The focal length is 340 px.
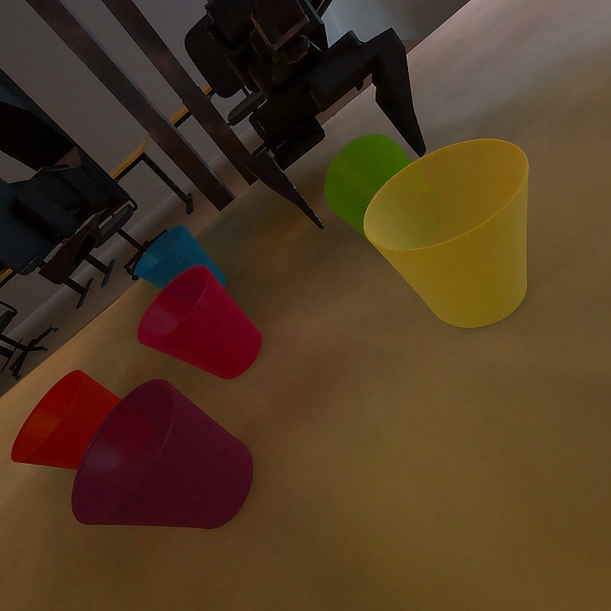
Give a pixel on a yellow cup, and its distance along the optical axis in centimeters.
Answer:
(479,230), 14.0 centimeters

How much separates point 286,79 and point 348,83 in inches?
1.89

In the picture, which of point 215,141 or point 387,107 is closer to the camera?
point 387,107

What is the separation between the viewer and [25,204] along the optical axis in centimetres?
30.5

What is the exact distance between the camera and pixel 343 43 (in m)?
0.253

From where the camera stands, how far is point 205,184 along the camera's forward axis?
764mm

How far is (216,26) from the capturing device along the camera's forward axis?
0.282 m

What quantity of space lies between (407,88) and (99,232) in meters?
0.301

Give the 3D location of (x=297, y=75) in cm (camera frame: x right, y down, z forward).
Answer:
(-0.6, -17.7, 26.1)

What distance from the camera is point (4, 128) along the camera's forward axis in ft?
1.742

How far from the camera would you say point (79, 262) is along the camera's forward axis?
1.074ft

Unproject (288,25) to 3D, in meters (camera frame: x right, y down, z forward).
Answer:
(-0.010, -0.162, 0.196)

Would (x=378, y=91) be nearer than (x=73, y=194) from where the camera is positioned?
Yes

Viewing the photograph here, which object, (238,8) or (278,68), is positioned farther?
(238,8)

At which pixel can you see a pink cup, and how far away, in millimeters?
[204, 319], 254 millimeters

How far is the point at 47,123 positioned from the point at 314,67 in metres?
0.534

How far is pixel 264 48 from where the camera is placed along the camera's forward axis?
261 mm

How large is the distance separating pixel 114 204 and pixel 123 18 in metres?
0.316

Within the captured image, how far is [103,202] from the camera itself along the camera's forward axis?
22.76 inches

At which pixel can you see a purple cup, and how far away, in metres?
(196,482), 0.187 metres
